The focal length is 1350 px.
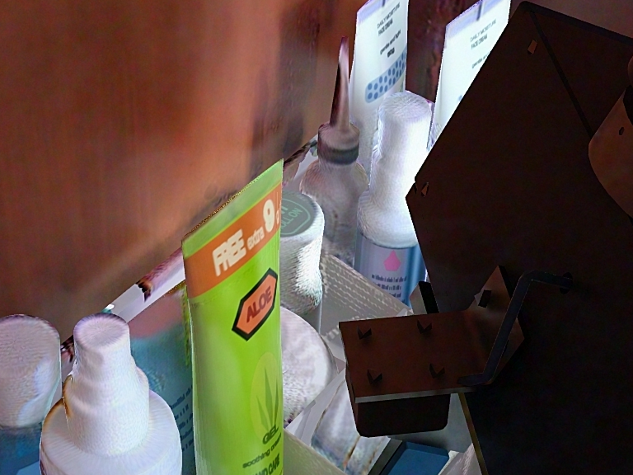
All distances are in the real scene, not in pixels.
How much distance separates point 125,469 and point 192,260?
6.0cm

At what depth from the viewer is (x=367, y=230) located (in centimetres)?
50.5

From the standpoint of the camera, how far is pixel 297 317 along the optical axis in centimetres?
48.8

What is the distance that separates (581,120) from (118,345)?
0.431 ft

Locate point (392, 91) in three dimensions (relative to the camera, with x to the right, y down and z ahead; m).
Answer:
(0.029, -0.056, 0.516)

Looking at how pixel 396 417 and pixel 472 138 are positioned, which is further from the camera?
pixel 472 138

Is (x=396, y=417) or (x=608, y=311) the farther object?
(x=396, y=417)

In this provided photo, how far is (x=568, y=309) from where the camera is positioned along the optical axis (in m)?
0.318

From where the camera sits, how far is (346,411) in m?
0.460

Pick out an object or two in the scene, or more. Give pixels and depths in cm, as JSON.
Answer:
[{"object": "lime green tube", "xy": [227, 342], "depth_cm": 39.9}, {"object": "small nozzle bottle", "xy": [339, 186], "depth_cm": 50.4}]

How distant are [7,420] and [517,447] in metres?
0.157

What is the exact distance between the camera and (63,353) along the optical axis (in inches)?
17.74

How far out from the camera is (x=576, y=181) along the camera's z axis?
328 mm

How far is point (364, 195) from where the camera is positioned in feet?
1.663

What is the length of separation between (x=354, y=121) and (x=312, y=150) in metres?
0.035

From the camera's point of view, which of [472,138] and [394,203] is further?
[394,203]

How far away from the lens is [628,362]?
29.2cm

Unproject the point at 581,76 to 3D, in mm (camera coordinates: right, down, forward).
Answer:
(69, -42, 354)
